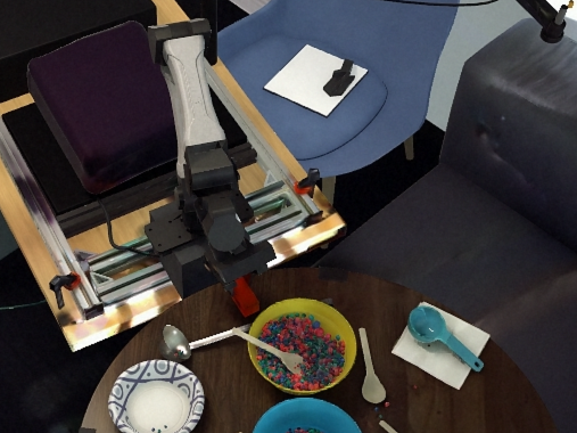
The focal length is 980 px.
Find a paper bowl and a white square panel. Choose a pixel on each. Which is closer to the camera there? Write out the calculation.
Paper bowl: pixel (157, 387), depth ≈ 162.1 cm
White square panel: pixel (307, 78), depth ≈ 306.6 cm
Depths: 162.1 < 306.6
Answer: paper bowl
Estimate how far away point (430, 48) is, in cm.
292.5
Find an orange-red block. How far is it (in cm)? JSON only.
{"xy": [249, 299], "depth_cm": 167.5}
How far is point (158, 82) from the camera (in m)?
2.049
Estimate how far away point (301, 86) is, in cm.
303.9
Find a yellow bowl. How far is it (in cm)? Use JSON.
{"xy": [341, 326], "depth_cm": 161.8}
